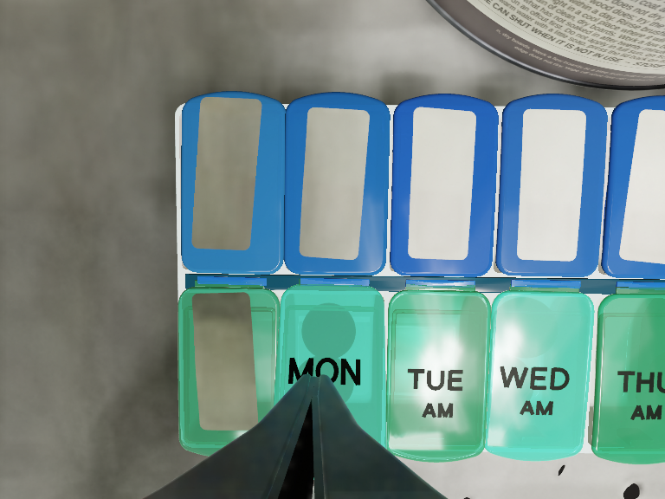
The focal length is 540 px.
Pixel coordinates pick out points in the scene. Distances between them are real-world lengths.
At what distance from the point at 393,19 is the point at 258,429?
12.6 cm

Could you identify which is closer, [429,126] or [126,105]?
[429,126]

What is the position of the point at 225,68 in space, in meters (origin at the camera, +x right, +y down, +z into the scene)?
(-0.031, -0.053, 0.157)

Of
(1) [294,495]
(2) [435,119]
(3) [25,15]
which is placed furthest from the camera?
(3) [25,15]

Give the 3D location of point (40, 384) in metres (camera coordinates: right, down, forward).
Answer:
(-0.092, 0.042, 0.168)

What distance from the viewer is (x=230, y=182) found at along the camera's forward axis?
0.425ft

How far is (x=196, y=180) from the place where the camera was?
0.130 m

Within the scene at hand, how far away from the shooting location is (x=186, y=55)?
6.20 inches

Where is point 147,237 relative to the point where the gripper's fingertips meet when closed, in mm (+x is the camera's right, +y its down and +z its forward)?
(-52, -34, 45)

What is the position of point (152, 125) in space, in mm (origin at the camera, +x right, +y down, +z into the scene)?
(-54, -37, 160)

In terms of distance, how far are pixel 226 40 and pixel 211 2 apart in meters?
0.012

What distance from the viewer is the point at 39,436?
0.170m

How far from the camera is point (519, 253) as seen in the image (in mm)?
131

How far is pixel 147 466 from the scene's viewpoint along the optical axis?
0.171 metres

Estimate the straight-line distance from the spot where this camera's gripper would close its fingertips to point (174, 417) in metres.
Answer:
0.073

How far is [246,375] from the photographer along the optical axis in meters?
0.134

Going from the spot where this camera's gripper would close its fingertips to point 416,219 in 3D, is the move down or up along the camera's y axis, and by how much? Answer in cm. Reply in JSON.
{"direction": "up", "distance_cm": 3.8}

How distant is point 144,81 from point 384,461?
136 mm

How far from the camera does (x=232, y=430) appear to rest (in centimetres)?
13.6

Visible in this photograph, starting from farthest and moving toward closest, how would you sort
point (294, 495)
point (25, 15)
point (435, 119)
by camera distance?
point (25, 15), point (435, 119), point (294, 495)

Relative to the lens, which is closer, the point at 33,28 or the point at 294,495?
the point at 294,495

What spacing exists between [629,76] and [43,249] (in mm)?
176

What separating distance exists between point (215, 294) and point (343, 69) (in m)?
0.076

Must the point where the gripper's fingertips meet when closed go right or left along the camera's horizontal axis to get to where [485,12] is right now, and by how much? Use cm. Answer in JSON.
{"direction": "right", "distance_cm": 4.3}

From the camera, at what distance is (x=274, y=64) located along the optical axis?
0.514 ft
